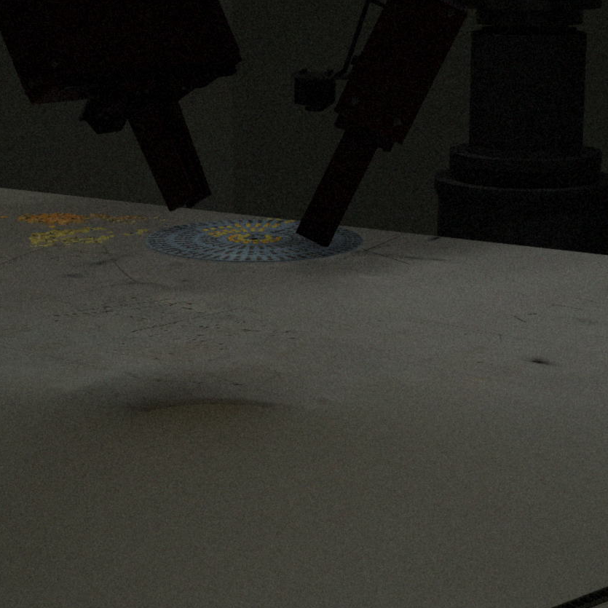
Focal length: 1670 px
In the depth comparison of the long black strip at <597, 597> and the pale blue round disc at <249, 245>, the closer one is the long black strip.
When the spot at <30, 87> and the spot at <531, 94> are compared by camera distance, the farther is the spot at <531, 94>.
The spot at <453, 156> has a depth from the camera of 4.9 feet.
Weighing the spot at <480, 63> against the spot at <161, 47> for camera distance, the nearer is the spot at <161, 47>.
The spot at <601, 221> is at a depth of 4.8 feet.
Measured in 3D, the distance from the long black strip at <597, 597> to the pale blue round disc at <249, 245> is 1.9 feet.
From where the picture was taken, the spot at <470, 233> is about 4.8 feet away.
